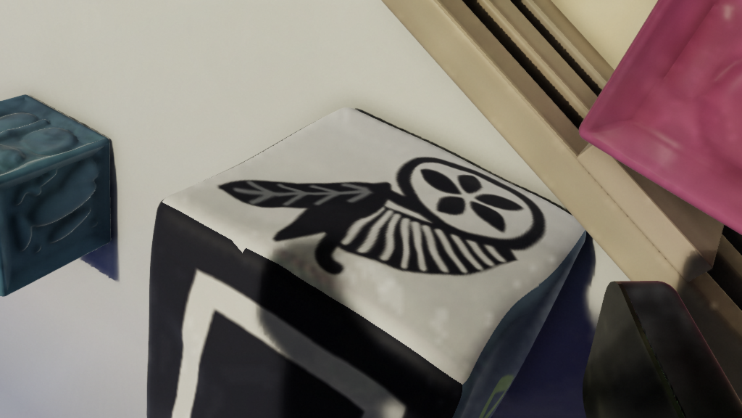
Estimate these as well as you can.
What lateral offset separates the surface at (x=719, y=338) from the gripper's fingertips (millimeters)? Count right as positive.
+76
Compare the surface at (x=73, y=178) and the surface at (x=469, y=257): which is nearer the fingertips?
surface at (x=469, y=257)
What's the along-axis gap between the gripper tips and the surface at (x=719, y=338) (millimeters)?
16
